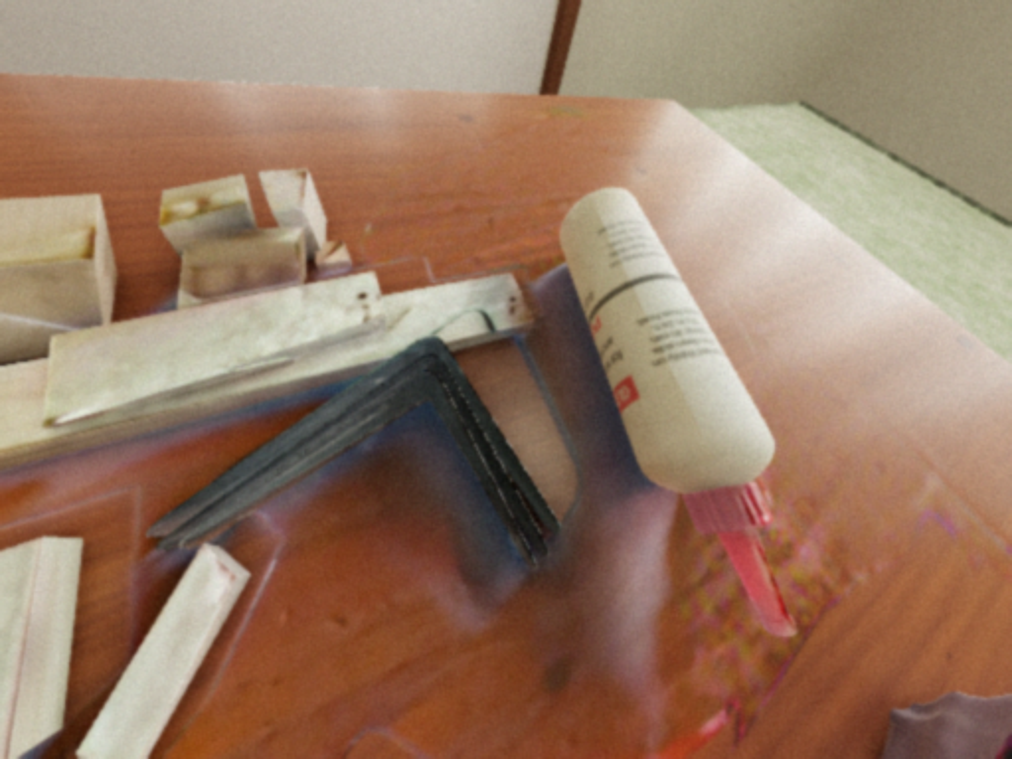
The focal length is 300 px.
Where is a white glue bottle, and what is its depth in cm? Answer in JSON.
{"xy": [653, 360], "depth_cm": 14.4}
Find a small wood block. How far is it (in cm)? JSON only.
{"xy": [151, 700], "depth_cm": 9.2}
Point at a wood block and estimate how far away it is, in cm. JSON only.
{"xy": [287, 208], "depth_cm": 16.7}
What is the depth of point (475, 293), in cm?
19.2
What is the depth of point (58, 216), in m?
0.13
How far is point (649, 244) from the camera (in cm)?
17.3
